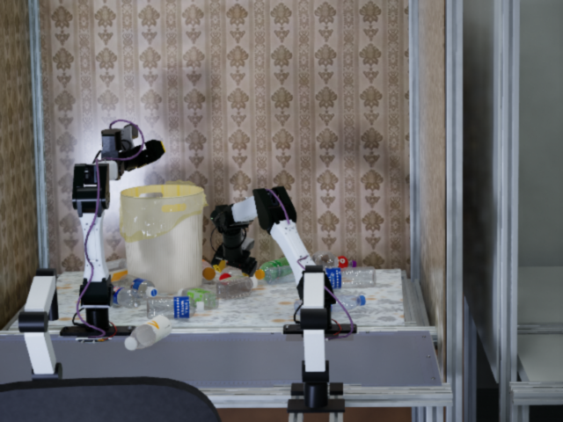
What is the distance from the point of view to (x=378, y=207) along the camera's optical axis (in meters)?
4.568

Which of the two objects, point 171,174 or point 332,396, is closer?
point 332,396

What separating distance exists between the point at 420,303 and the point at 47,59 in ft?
4.695

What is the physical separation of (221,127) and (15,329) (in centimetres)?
101.4

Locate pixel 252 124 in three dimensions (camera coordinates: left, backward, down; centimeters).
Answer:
(9.5, -453.7, -27.9)

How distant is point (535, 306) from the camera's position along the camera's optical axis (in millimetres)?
4046

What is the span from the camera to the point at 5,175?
4164mm

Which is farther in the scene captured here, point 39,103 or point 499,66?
point 39,103

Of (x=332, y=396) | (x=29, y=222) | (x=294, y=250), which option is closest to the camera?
(x=332, y=396)

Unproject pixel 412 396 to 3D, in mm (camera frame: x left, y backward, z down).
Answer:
(-303, -3268, 430)

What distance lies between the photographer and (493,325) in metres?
3.607

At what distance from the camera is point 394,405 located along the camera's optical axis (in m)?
3.274

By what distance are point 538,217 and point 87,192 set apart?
156.5 cm

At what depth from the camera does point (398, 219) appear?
15.002ft

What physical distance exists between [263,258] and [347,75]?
2.163 feet

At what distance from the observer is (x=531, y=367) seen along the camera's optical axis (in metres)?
3.463

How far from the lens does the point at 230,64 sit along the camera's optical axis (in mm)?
4507
